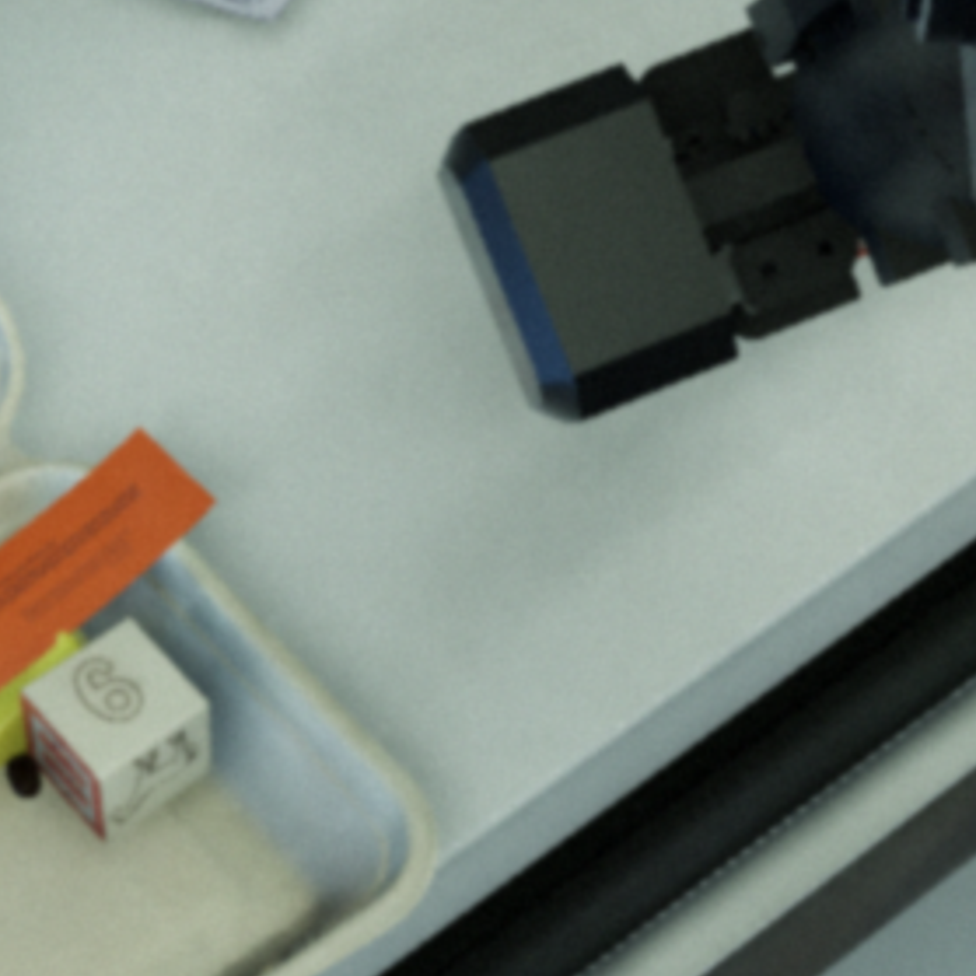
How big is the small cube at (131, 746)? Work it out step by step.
Actual size ≈ 3.9 cm
Opposite edges: (68, 658), (167, 796)
Size in pixels = √((167 - 68)² + (796 - 658)²) = 170 px
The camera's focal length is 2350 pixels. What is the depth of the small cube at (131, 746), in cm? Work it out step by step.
Depth = focal length × actual size / size in pixels = 2350 × 3.9 / 170 = 53.9 cm
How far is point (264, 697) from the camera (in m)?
0.520
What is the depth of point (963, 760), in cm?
57.3
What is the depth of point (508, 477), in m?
0.566
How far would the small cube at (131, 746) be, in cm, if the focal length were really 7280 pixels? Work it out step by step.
Depth = focal length × actual size / size in pixels = 7280 × 3.9 / 170 = 167.0 cm
